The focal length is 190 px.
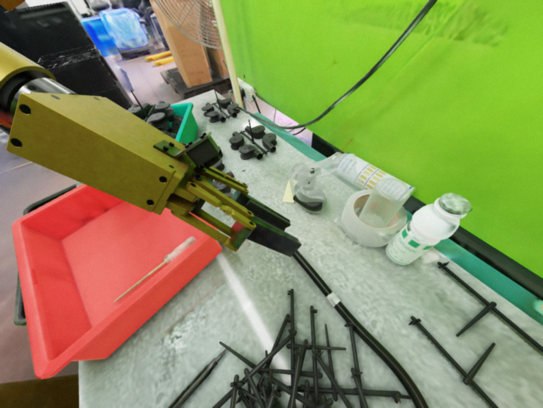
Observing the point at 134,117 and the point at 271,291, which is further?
the point at 271,291

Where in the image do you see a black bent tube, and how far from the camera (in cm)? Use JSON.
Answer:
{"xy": [404, 381], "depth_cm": 23.8}

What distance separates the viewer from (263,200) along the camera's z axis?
0.456 m

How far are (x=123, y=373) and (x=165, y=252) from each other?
18.7cm

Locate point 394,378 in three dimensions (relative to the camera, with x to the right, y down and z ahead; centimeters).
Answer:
(16.4, 23.3, 25.0)

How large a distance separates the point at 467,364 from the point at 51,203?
0.774 m

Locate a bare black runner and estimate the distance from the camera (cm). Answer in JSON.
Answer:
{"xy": [492, 306], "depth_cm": 27.6}

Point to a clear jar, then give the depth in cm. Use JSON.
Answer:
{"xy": [390, 198], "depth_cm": 29.4}

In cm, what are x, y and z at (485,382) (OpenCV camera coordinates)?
(27.5, 22.9, 24.0)

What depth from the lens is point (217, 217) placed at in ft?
1.435

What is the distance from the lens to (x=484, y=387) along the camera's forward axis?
23.8cm

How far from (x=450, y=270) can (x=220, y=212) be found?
458 millimetres

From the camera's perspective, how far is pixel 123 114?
17.0cm

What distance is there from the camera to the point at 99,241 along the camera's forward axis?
42.0cm

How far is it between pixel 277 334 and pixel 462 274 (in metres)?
0.328

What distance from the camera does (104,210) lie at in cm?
47.0

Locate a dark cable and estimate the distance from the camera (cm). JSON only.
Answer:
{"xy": [420, 15], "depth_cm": 23.6}

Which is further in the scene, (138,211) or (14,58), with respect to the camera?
(138,211)

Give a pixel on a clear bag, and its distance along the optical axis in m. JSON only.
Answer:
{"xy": [310, 183], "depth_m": 0.412}

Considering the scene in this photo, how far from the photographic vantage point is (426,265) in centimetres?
33.2

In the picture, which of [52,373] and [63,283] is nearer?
[52,373]

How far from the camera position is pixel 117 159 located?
0.130m

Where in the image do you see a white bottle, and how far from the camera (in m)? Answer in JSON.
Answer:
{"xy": [407, 248], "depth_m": 0.293}
